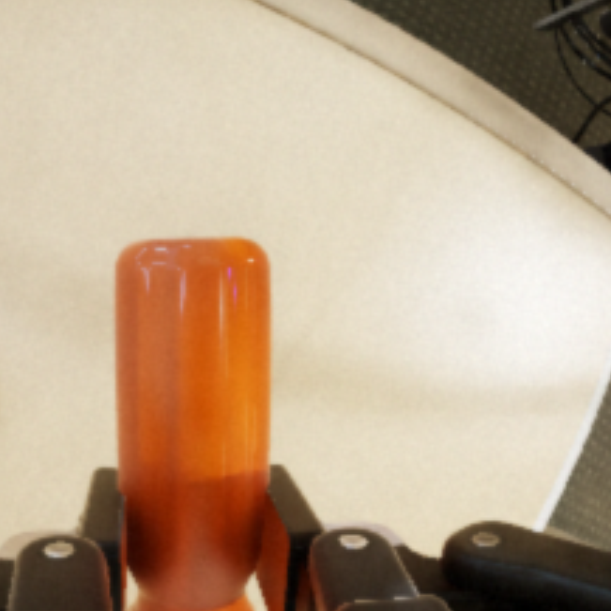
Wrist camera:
Out of the orange screwdriver seen at (178, 496) and the spot at pixel (496, 40), the one further from the camera is the spot at pixel (496, 40).
Of the spot at pixel (71, 491) and the spot at pixel (474, 164), the more distant from the viewpoint is the spot at pixel (474, 164).
The spot at pixel (29, 68) is at a depth of 18 cm.
Of the spot at pixel (342, 97) and the spot at pixel (527, 474), the one with the larger depth is the spot at pixel (527, 474).
A straight line from the orange screwdriver seen at (178, 496) to the spot at pixel (342, 97) would be 17 cm long.
The depth of the spot at pixel (516, 485) is 25 cm.
Measured in 3D, the distance from the spot at pixel (29, 68) to the spot at pixel (516, 485) is 27 cm.
